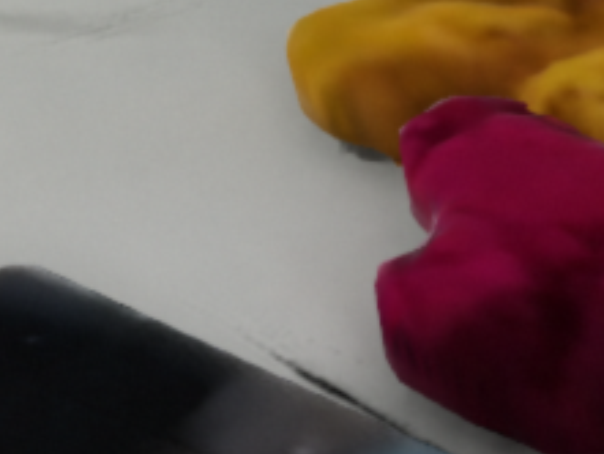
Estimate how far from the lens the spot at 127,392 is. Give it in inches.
17.5
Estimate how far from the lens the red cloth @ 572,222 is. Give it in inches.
17.6
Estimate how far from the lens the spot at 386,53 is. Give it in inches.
19.3
